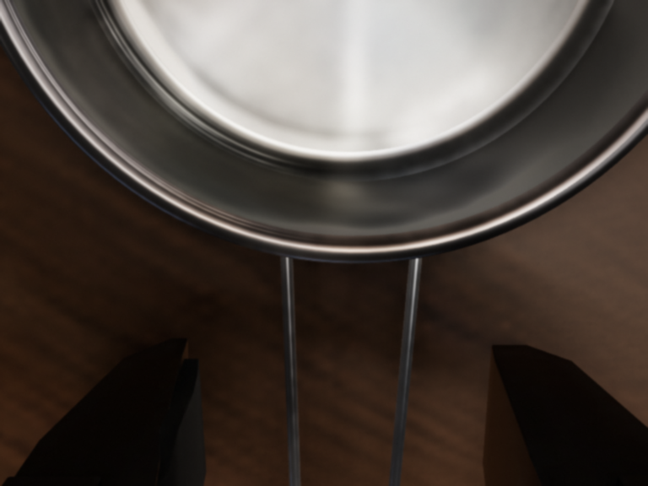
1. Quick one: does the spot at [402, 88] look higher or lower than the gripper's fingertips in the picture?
The spot at [402, 88] is higher in the picture.
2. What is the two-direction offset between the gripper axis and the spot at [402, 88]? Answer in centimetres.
You'd move 1.0 cm right and 5.0 cm up.
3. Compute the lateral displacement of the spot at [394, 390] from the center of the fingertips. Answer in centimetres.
For the spot at [394, 390]: 1.0 cm right.
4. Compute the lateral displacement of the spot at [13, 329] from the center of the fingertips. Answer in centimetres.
For the spot at [13, 329]: 6.2 cm left.
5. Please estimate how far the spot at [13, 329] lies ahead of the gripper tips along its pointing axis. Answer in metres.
0.024 m from the fingertips.
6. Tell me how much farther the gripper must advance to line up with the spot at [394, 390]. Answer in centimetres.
About 2.5 cm along the axis.
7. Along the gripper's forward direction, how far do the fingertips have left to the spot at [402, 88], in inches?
Roughly 0.9 in.
